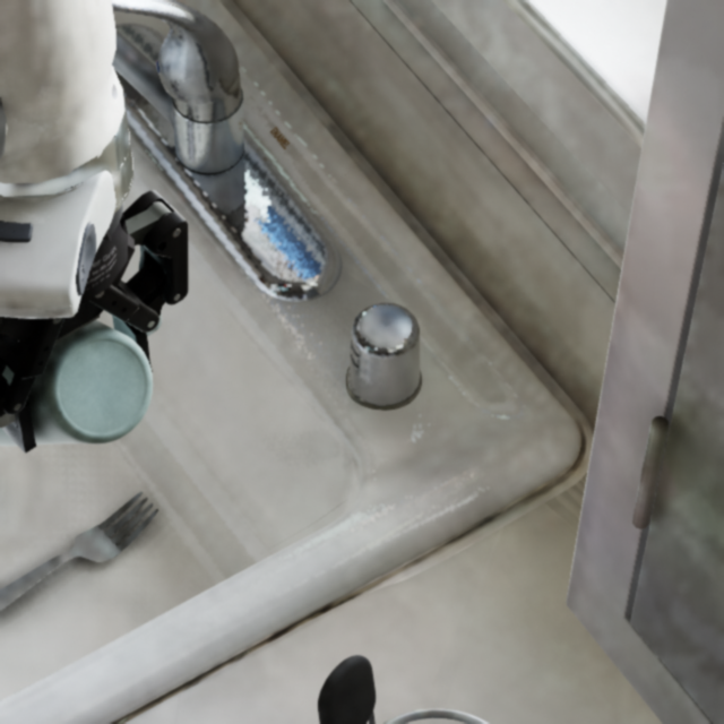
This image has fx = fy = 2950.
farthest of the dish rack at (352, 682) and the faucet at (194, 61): the faucet
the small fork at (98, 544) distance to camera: 1.94 m
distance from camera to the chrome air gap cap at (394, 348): 1.73 m
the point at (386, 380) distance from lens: 1.75 m
